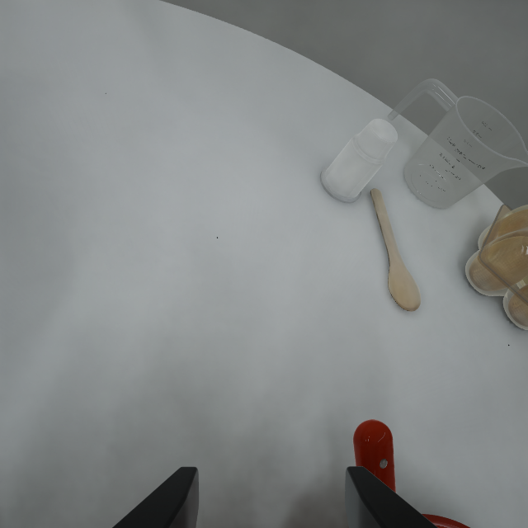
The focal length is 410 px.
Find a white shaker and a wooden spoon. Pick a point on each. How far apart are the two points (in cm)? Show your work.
White shaker: pixel (335, 177), depth ≈ 36.9 cm
Wooden spoon: pixel (396, 285), depth ≈ 35.0 cm
Difference in the image plane ≈ 10.9 cm
Depth difference = 36.9 - 35.0 = 1.9 cm
Total distance = √(difference in the image plane² + depth difference²) = √(10.9² + 1.9²) = 11.1 cm
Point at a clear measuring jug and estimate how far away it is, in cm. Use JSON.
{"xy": [457, 143], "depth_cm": 37.0}
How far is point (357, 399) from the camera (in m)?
0.28
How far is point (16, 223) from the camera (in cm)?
25.3
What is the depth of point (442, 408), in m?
0.31
